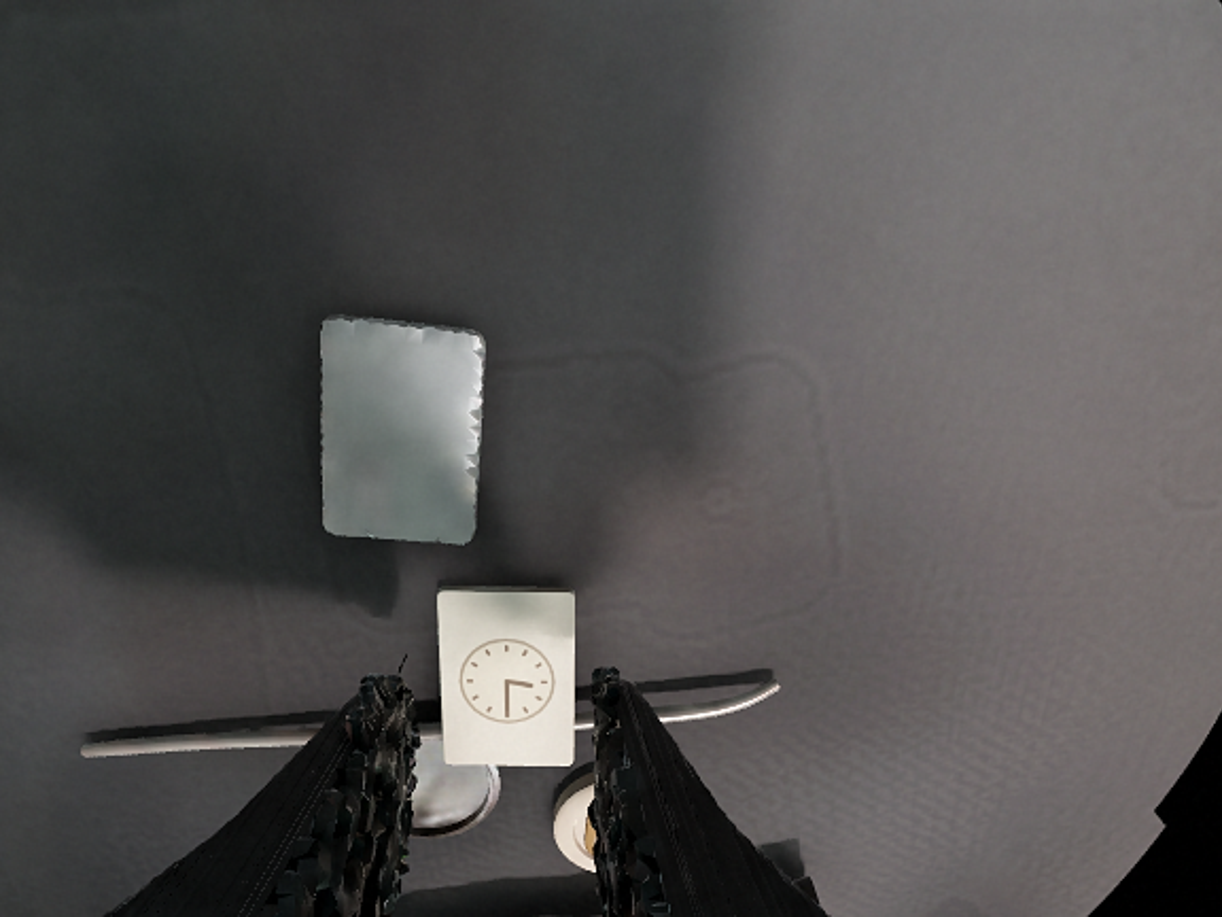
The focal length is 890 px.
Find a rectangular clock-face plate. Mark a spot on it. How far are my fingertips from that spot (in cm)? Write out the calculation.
Where the fingertips would meet: at (502, 715), depth ~ 10.8 cm
Rectangular clock-face plate: at (527, 669), depth ~ 12.4 cm
Ahead = object depth - fingertip depth = 12.4 - 10.8 = 1.6 cm
Right of the fingertips ~ 0.3 cm
Down from the fingertips ~ -0.2 cm
Straight-line distance = sqrt(ahead**2 + right**2 + down**2) = sqrt(1.6**2 + 0.3**2 + (-0.2)**2) = 1.6 cm
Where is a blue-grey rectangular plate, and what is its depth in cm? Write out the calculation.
Position in the image: (429, 476)
Opposite edges: (322, 425), (481, 434)
Span in pixels = sqrt((481 - 322)**2 + (434 - 425)**2) = 159 px
Actual span ~ 2.0 cm
Depth = focal length * actual span / span in pixels = 890 * 2.0 / 159 = 11.2 cm
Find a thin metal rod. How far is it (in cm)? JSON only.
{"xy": [179, 744], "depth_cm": 13.2}
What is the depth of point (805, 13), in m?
0.091
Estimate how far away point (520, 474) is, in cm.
11.6
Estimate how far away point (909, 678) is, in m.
0.132
